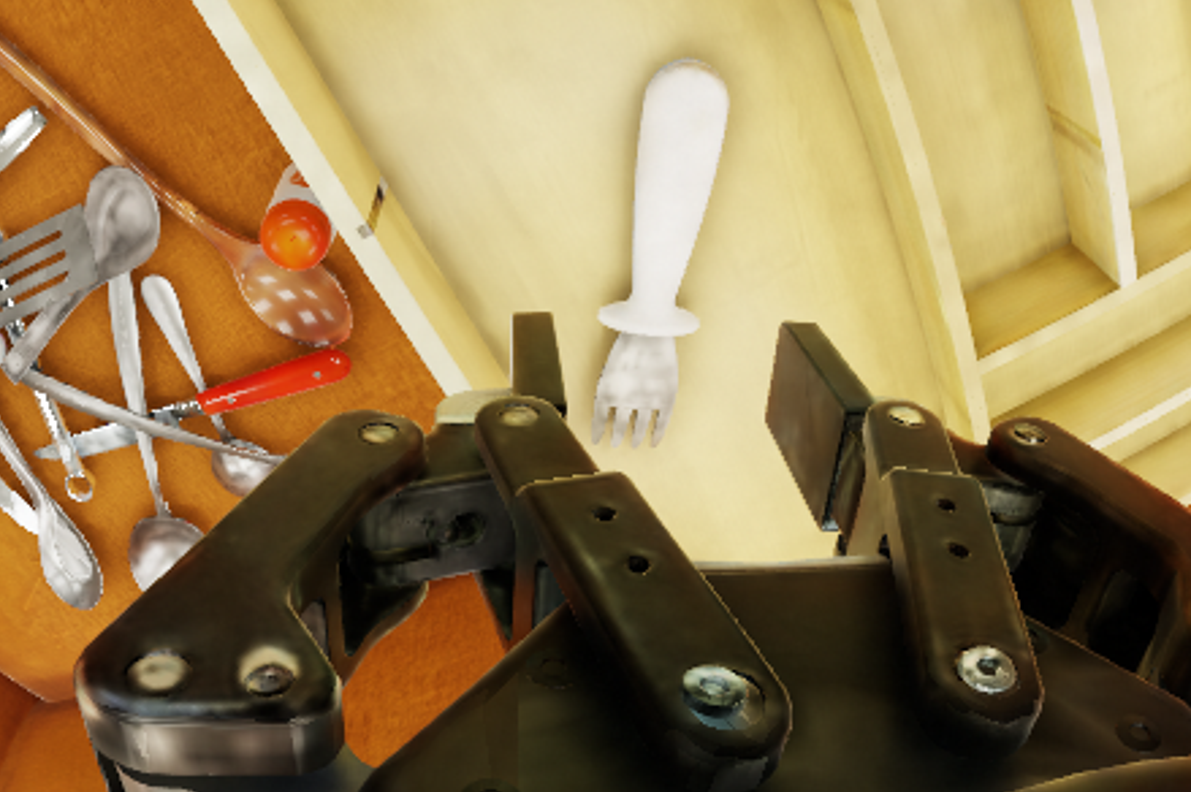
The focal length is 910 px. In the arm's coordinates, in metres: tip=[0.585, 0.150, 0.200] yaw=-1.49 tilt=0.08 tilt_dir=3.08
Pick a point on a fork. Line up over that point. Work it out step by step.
Fork: at (679, 204)
Where the gripper would land: (604, 172)
Offset right in the picture: about 0.022 m
Offset up in the picture: about -0.004 m
Picture right, in the arm's axes = (cos(yaw), sin(yaw)) = (cos(-1.49), sin(-1.49)) = (0.081, -0.997)
Picture up, in the arm's axes = (-sin(yaw), cos(yaw)) = (0.997, 0.081)
Move = offset right * picture right + offset up * picture up = 0.022 * (0.081, -0.997) + (-0.004) * (0.997, 0.081) = (-0.002, -0.022) m
Target = tip + move = (0.585, 0.150) + (-0.002, -0.022) = (0.583, 0.128) m
Length of the move = sqrt((-0.002)^2 + (-0.022)^2) = 0.022 m
Lined up before moving (within 0.02 m)? 0.022 >= 0.02, so no
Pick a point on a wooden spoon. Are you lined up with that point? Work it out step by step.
Wooden spoon: at (313, 315)
Where the gripper would land: (604, 172)
Offset right in the picture: about -0.118 m
Offset up in the picture: about -0.112 m
Picture right, in the arm's axes = (cos(yaw), sin(yaw)) = (cos(-1.49), sin(-1.49)) = (0.081, -0.997)
Picture up, in the arm's axes = (-sin(yaw), cos(yaw)) = (0.997, 0.081)
Move = offset right * picture right + offset up * picture up = -0.118 * (0.081, -0.997) + (-0.112) * (0.997, 0.081) = (-0.121, 0.109) m
Target = tip + move = (0.585, 0.150) + (-0.121, 0.109) = (0.464, 0.259) m
Length of the move = sqrt((-0.121)^2 + 0.109^2) = 0.163 m
Lined up (within 0.02 m)? 0.163 >= 0.02, so no
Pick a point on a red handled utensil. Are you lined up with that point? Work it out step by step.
Red handled utensil: at (332, 362)
Where the gripper would land: (604, 172)
Offset right in the picture: about -0.108 m
Offset up in the picture: about -0.130 m
Picture right, in the arm's axes = (cos(yaw), sin(yaw)) = (cos(-1.49), sin(-1.49)) = (0.081, -0.997)
Picture up, in the arm's axes = (-sin(yaw), cos(yaw)) = (0.997, 0.081)
Move = offset right * picture right + offset up * picture up = -0.108 * (0.081, -0.997) + (-0.130) * (0.997, 0.081) = (-0.138, 0.097) m
Target = tip + move = (0.585, 0.150) + (-0.138, 0.097) = (0.447, 0.247) m
Length of the move = sqrt((-0.138)^2 + 0.097^2) = 0.169 m
Lined up (within 0.02 m)? 0.169 >= 0.02, so no
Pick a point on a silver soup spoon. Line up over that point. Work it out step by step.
Silver soup spoon: at (128, 237)
Where the gripper would land: (604, 172)
Offset right in the picture: about -0.205 m
Offset up in the picture: about -0.072 m
Picture right, in the arm's axes = (cos(yaw), sin(yaw)) = (cos(-1.49), sin(-1.49)) = (0.081, -0.997)
Picture up, in the arm's axes = (-sin(yaw), cos(yaw)) = (0.997, 0.081)
Move = offset right * picture right + offset up * picture up = -0.205 * (0.081, -0.997) + (-0.072) * (0.997, 0.081) = (-0.088, 0.199) m
Target = tip + move = (0.585, 0.150) + (-0.088, 0.199) = (0.497, 0.349) m
Length of the move = sqrt((-0.088)^2 + 0.199^2) = 0.218 m
Lined up before moving (within 0.02 m)? 0.218 >= 0.02, so no
